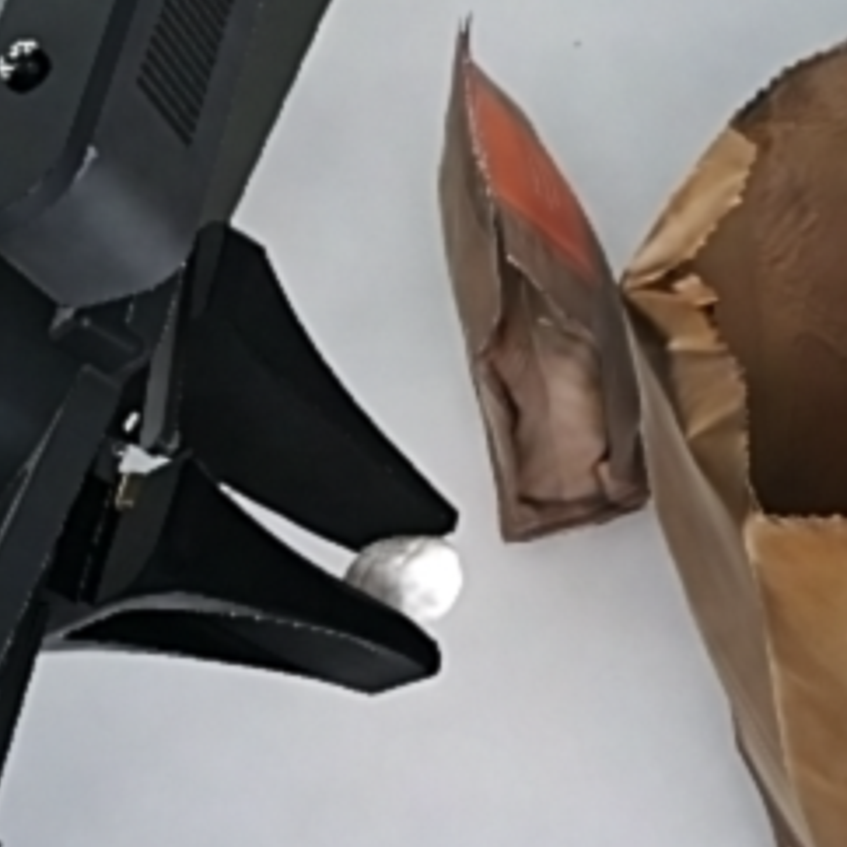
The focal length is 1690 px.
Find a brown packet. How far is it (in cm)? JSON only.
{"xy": [533, 407], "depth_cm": 63.1}
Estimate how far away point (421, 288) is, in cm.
79.7
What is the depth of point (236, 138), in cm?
219.8
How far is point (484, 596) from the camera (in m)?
0.663
